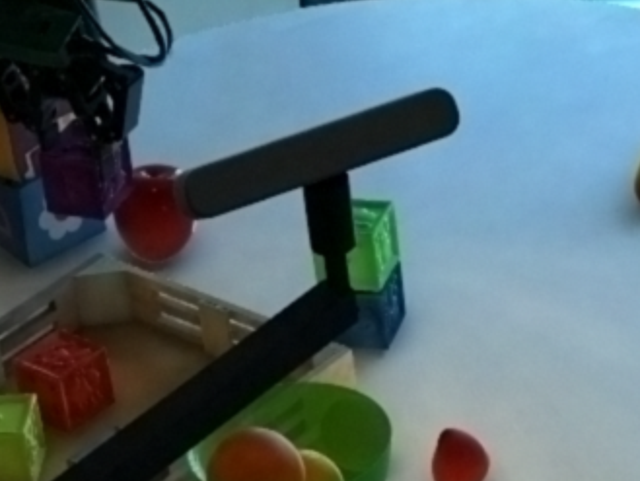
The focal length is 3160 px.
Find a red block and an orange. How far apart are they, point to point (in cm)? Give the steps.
Red block: pixel (65, 367), depth ≈ 249.7 cm
Orange: pixel (279, 466), depth ≈ 228.6 cm
Difference in the image plane ≈ 19.0 cm
Depth difference = 249.7 − 228.6 = 21.1 cm
Total distance = √(difference in the image plane² + depth difference²) = √(19.0² + 21.1²) = 28.4 cm
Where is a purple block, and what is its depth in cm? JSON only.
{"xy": [80, 193], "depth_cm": 252.9}
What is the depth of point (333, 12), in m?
3.081
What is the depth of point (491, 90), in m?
2.919
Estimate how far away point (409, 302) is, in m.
2.632
